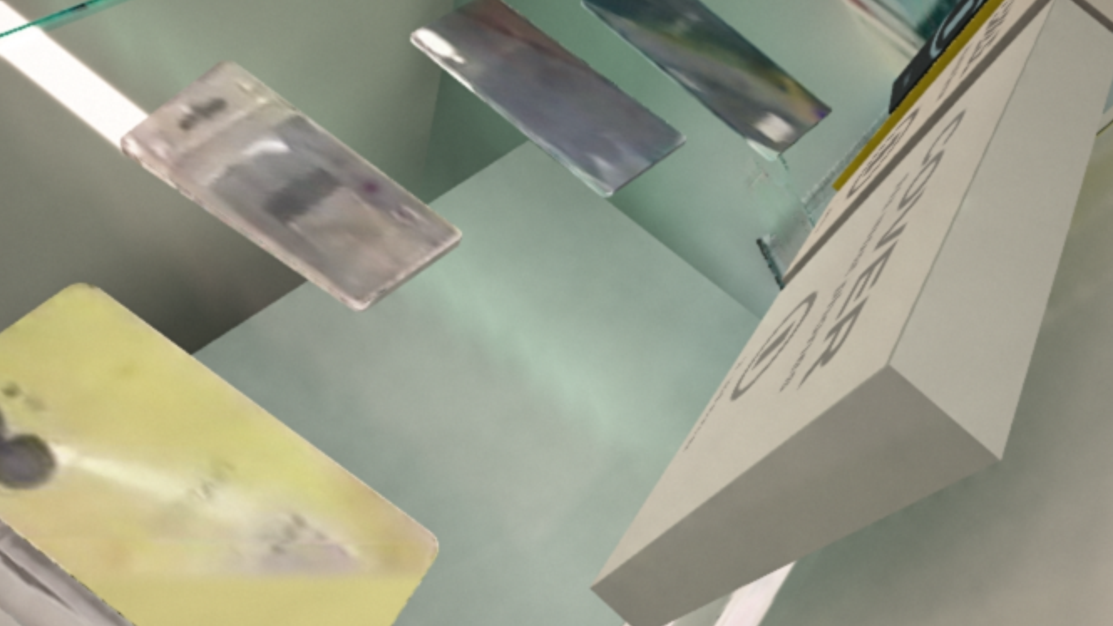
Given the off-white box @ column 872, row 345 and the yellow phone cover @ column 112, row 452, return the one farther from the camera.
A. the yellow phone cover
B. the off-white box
A.
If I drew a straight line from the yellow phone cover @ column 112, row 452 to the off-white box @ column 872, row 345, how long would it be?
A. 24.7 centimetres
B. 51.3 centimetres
A.
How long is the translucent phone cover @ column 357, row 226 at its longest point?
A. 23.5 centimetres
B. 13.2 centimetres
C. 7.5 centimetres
B.
